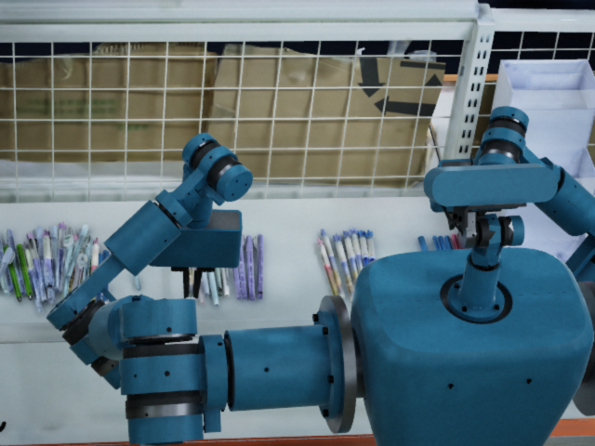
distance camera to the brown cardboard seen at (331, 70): 10 ft
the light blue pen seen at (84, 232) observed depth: 10 ft
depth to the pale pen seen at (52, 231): 10 ft
